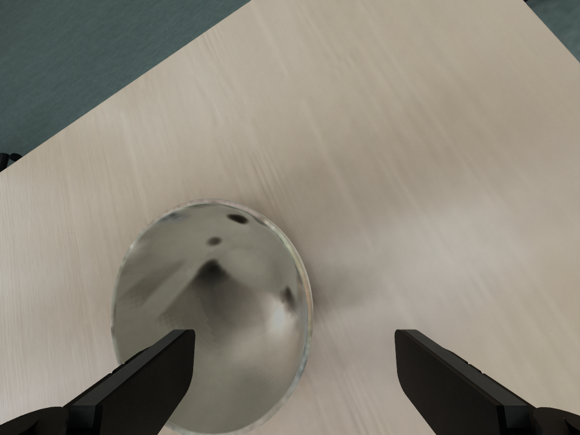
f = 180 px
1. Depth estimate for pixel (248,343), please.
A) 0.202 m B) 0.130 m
B) 0.130 m
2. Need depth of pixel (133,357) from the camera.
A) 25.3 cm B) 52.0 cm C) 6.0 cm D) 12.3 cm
C) 6.0 cm
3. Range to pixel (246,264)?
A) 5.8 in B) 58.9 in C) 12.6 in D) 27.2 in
A) 5.8 in
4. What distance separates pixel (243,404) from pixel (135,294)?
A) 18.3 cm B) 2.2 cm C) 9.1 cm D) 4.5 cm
C) 9.1 cm
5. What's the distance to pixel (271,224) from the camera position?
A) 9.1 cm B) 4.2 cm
A) 9.1 cm
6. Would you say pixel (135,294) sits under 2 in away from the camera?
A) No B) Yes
A) No
